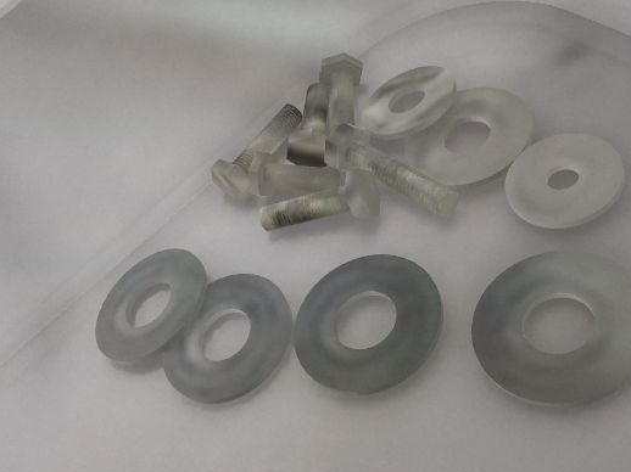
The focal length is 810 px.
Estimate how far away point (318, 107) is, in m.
0.187
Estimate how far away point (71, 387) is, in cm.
18.0
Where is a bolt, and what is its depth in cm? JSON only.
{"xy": [262, 180], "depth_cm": 17.9}
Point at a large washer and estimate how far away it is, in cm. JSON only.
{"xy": [396, 354], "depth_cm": 14.3}
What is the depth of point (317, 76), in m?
0.198
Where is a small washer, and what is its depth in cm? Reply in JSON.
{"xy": [579, 158], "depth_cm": 15.1}
